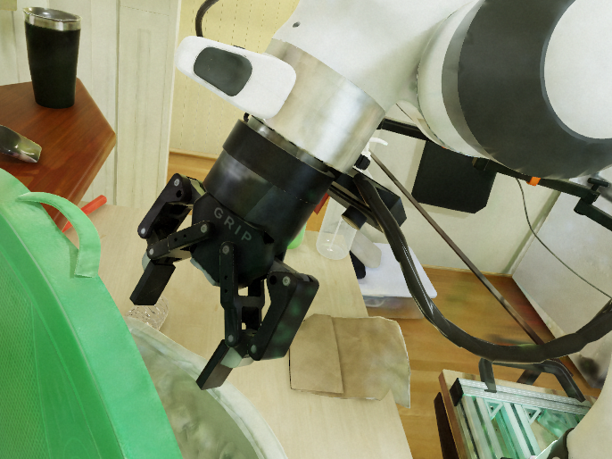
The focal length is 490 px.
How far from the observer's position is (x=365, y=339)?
82.5cm

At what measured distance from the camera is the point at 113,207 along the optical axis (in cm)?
98.9

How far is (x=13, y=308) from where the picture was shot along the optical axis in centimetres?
22.1

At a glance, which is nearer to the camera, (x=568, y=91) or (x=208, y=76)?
(x=568, y=91)

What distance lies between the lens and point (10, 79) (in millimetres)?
1879

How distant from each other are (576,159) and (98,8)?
77.88 inches

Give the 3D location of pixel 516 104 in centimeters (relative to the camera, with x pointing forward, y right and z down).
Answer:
(20.8, 9.0, -5.3)

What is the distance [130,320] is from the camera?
1.586 feet

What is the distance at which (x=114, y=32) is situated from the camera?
1851 mm

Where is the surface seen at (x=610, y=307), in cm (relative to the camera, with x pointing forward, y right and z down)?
(26.9, 16.7, 4.3)

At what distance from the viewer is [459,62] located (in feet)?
0.73

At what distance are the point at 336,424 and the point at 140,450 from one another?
563 mm

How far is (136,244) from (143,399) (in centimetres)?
77.8

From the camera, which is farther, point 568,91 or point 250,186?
point 250,186

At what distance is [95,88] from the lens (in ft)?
6.43

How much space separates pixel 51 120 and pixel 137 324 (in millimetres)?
642

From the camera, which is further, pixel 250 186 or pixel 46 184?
pixel 46 184
